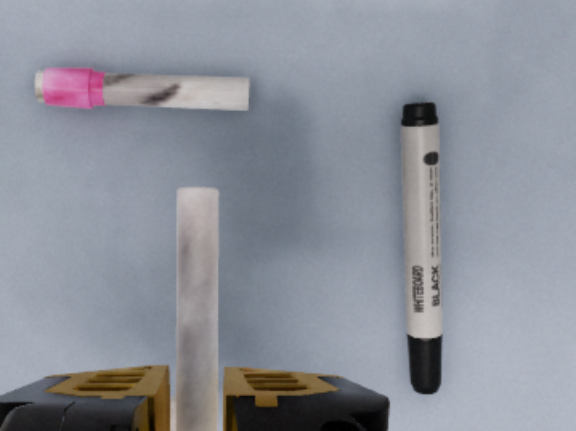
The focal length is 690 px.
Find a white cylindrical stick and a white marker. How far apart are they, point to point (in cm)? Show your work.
White cylindrical stick: at (191, 305), depth ~ 16.9 cm
White marker: at (427, 319), depth ~ 32.8 cm
Difference across the image ~ 11.1 cm
Depth difference = 32.8 - 16.9 = 15.9 cm
Total distance = sqrt(difference across the image**2 + depth difference**2) = sqrt(11.1**2 + 15.9**2) = 19.4 cm
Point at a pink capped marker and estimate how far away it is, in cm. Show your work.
Location: (215, 96)
Edge pixels: (102, 89), (248, 94)
Size in pixels = sqrt((248 - 102)**2 + (94 - 89)**2) = 146 px
Physical size ~ 6.6 cm
Distance = focal length * physical size / size in pixels = 690 * 6.6 / 146 = 31.2 cm
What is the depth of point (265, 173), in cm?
33.1
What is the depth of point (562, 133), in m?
0.32
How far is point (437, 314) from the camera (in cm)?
32.9
